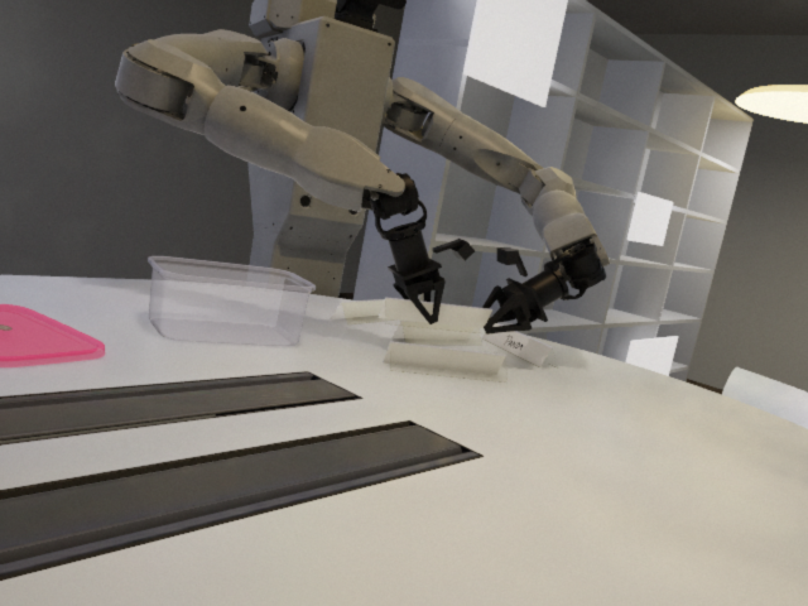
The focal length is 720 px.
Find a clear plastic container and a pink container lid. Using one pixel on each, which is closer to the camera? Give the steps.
Clear plastic container: pixel (210, 289), depth ≈ 103.7 cm
Pink container lid: pixel (20, 338), depth ≈ 88.0 cm
Depths: 88.0 < 103.7
Answer: pink container lid
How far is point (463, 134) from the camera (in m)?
1.71
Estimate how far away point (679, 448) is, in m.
0.98
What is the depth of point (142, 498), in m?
0.57
